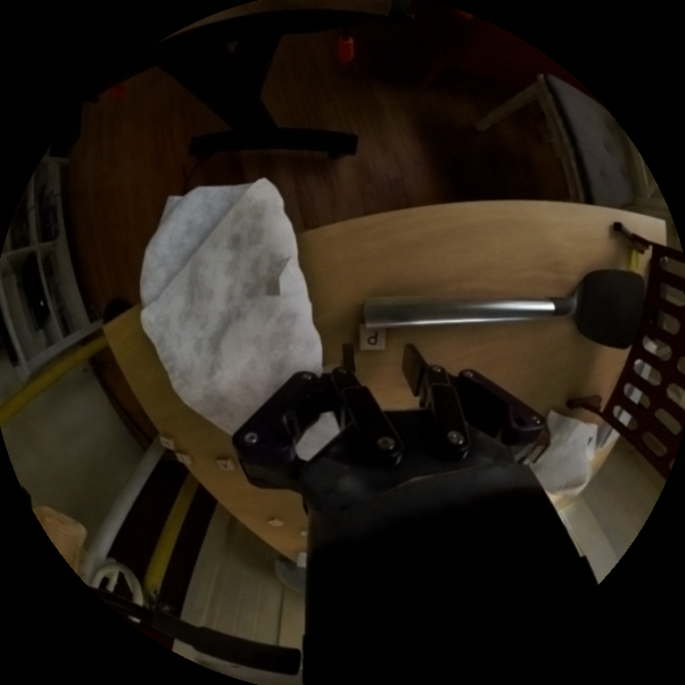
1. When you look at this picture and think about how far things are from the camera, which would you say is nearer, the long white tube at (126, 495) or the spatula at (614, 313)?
That's the spatula.
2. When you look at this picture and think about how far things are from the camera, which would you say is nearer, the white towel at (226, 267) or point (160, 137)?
That's the white towel at (226, 267).
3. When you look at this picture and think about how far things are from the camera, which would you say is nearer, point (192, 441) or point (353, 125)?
That's point (192, 441).
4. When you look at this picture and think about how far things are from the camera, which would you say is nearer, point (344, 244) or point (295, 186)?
That's point (344, 244).
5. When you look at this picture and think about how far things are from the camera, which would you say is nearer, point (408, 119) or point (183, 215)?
That's point (183, 215).
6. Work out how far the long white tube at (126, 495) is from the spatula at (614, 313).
Best guess: 0.817 m.
